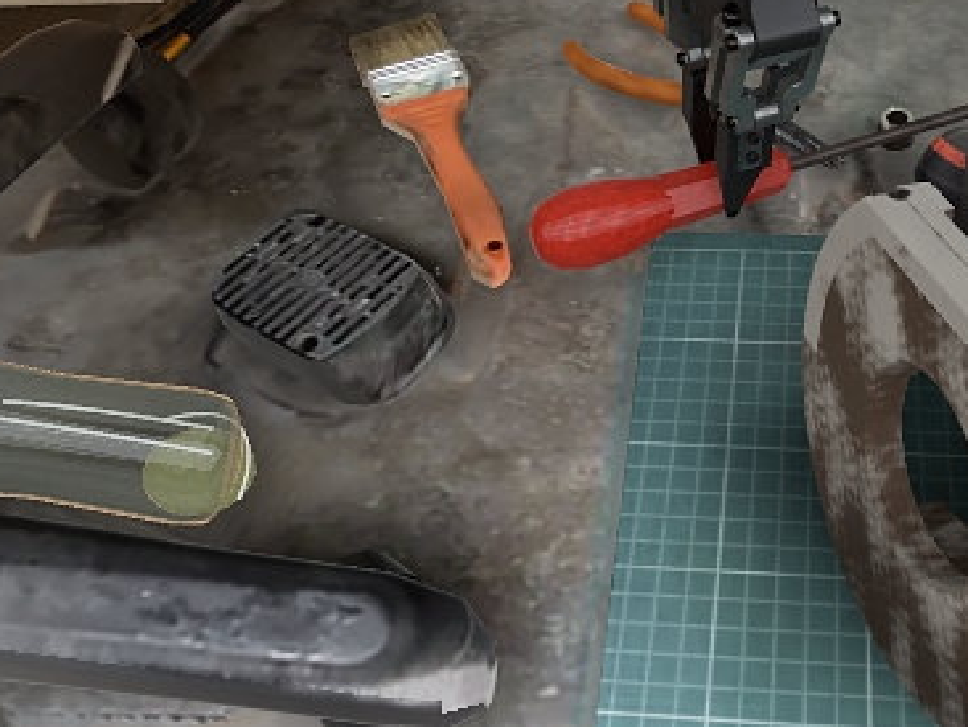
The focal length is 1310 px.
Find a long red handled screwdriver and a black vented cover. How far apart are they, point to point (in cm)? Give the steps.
Long red handled screwdriver: at (588, 239), depth ≈ 52.4 cm
Black vented cover: at (323, 286), depth ≈ 54.6 cm
Offset across the image ≈ 11.3 cm
Depth offset = 54.6 − 52.4 = 2.2 cm
Straight-line distance = √(offset across the image² + depth offset²) = √(11.3² + 2.2²) = 11.5 cm
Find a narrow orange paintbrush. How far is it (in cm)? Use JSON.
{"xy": [424, 77], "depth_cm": 67.0}
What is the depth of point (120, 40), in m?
0.592
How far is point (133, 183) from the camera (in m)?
0.631
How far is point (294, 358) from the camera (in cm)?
52.7
